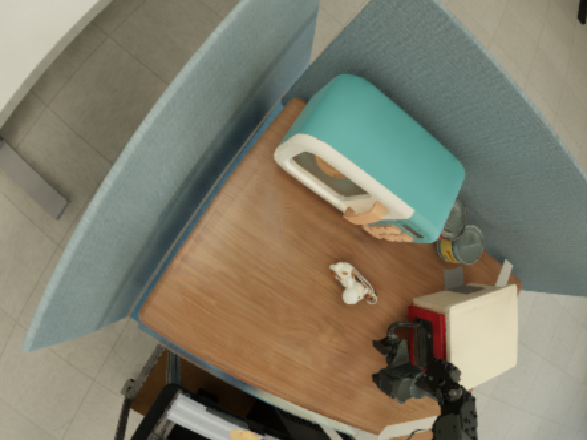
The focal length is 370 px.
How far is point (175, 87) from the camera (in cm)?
32.7
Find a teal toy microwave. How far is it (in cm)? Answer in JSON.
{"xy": [330, 152], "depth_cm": 38.2}
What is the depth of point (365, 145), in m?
0.399
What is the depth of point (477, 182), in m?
0.508
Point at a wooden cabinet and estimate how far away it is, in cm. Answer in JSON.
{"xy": [478, 323], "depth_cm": 49.5}
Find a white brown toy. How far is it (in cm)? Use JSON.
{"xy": [349, 295], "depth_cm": 49.9}
